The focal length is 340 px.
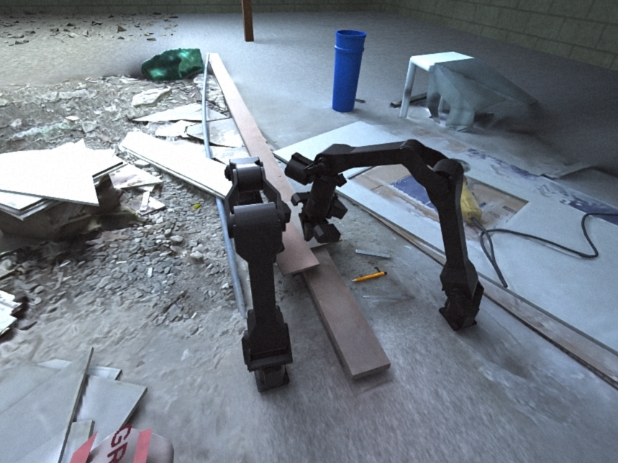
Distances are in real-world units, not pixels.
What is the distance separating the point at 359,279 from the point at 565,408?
489mm

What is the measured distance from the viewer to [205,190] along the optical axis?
1189mm

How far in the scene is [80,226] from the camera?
1.03 meters

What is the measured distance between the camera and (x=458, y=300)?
28.88 inches

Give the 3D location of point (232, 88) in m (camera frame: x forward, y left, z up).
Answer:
(2.011, 0.459, 0.866)

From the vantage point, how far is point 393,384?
2.291ft

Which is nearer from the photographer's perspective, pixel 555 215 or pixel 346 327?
pixel 346 327

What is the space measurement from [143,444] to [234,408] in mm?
207

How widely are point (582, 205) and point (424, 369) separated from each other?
3.159ft

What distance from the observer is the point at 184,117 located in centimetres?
172.6

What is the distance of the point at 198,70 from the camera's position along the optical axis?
2184 mm

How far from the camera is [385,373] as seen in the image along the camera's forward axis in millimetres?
715

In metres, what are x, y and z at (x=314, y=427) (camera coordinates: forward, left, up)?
(0.635, -0.010, -0.362)

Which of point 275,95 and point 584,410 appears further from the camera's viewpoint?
point 275,95

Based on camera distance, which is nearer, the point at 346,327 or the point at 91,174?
the point at 346,327

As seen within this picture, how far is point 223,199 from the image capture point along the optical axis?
3.752 feet

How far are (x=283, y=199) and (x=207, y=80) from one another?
1426 millimetres

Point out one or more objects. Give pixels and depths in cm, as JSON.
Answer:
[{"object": "long white pointed strip", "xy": [211, 171], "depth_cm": 124.7}, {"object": "long pinkish wooden plank", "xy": [354, 328], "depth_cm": 75.7}, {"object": "pale plastic stool", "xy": [480, 81], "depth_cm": 170.7}, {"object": "blue cylinder", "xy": [347, 54], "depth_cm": 166.5}]
